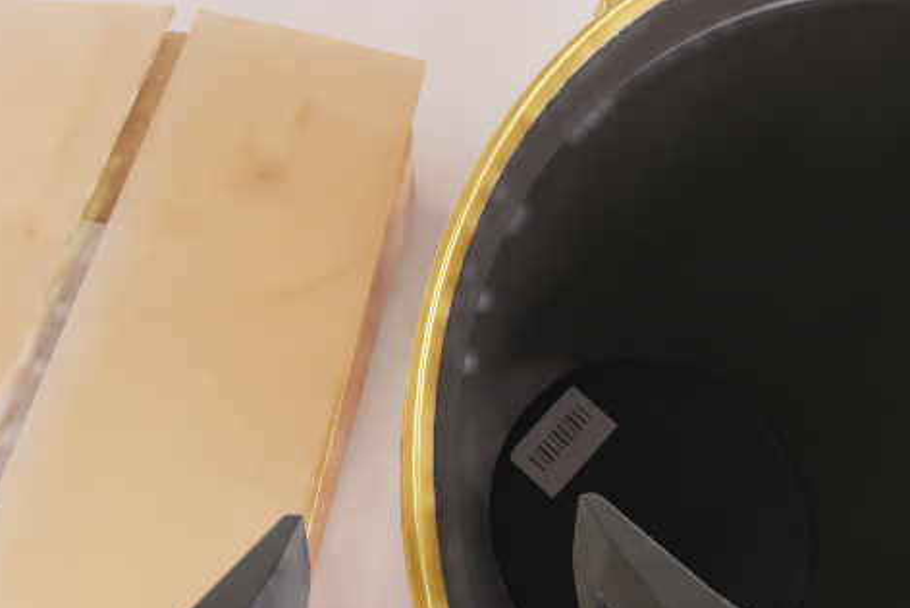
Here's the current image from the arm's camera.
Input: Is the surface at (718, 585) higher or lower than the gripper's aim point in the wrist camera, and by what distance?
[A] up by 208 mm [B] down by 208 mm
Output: B
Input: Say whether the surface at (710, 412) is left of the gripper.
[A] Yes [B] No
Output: B
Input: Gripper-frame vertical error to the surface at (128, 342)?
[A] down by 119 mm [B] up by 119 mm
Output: A
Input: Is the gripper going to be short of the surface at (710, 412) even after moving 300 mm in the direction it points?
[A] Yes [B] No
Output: B
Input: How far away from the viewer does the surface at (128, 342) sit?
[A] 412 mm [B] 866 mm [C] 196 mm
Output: A
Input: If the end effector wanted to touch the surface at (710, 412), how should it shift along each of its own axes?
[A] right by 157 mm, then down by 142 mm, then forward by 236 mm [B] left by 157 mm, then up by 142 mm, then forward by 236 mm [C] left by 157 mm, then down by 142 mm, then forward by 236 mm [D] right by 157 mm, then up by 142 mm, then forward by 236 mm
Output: A
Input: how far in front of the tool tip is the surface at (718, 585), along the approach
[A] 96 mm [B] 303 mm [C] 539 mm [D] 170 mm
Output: D
